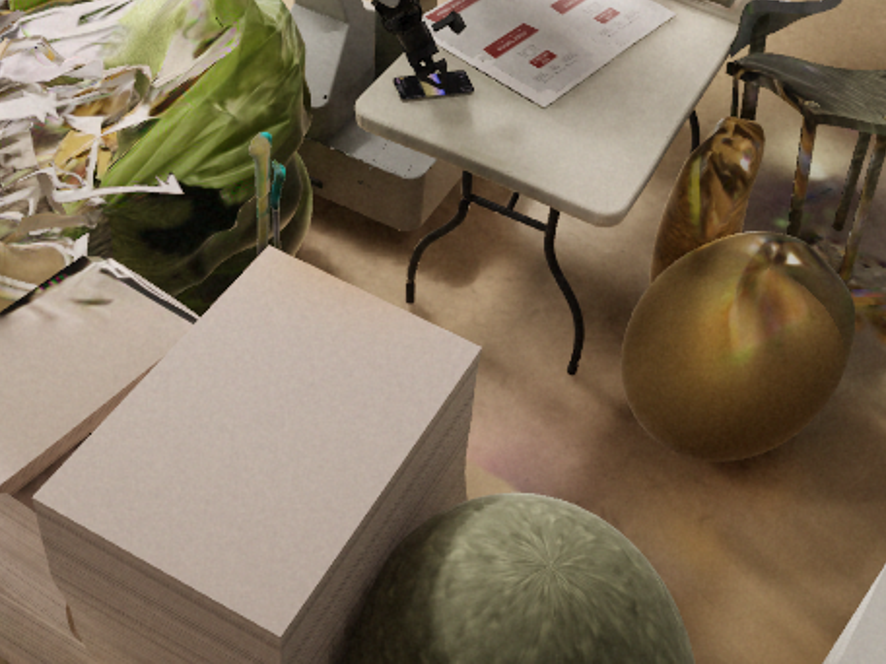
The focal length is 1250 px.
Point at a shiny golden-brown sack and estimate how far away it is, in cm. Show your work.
Position in the image: (706, 189)
Edge pixels: (670, 194), (745, 215)
Span in the image = sqrt((745 - 670)^2 + (215 - 194)^2) = 78 px
Physical span: about 18.0 cm
Distance = focal length * physical span / span in the image = 1250 * 18.0 / 78 = 288.5 cm
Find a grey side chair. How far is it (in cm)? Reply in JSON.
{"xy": [824, 90], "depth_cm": 293.8}
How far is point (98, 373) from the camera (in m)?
1.916
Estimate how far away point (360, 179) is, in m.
3.261
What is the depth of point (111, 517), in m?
1.652
